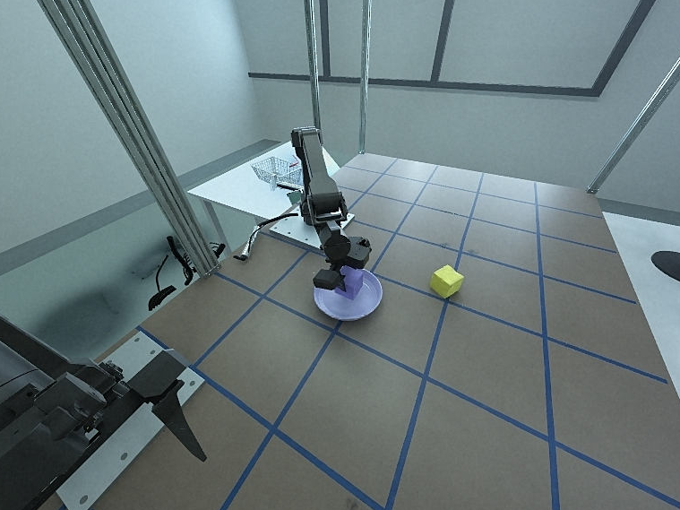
(1) How far is the yellow block located at (442, 280) from where the picture was taken in millimeters? Answer in a sentence.
Solution: The distance between the lens and the yellow block located at (442, 280) is 697 millimeters.
(2) Distance of the purple block located at (357, 279) from camera < 500 millimeters? Answer yes or no.
Solution: No
(3) Compute the depth of the white basket located at (267, 180) in camera coordinates. Measure in millimeters. Answer in a sentence.
Solution: From the viewpoint of this photo, the white basket located at (267, 180) is 1467 millimeters away.
(4) i need the depth for point (306, 264)
Measure in millimeters. Answer in a sentence.
Solution: The scene depth at point (306, 264) is 834 millimeters.
(5) How far into the scene is point (592, 329), counting from the camera in millimeters? Answer in a sentence.
Solution: Point (592, 329) appears at a camera distance of 635 millimeters.
(6) What's the camera depth reading for point (340, 321) in millimeters? Answer in a sentence.
Solution: The z-distance from the camera to point (340, 321) is 668 millimeters.
(7) depth from camera for point (202, 315)
Measure in millimeters. Answer in a sentence.
Solution: Point (202, 315) lies at roughly 690 millimeters from the camera.
(8) How far away from the viewer does point (581, 192) sit in millimeters? Answer in a sentence.
Solution: The estimated depth of point (581, 192) from the camera is 1158 millimeters.
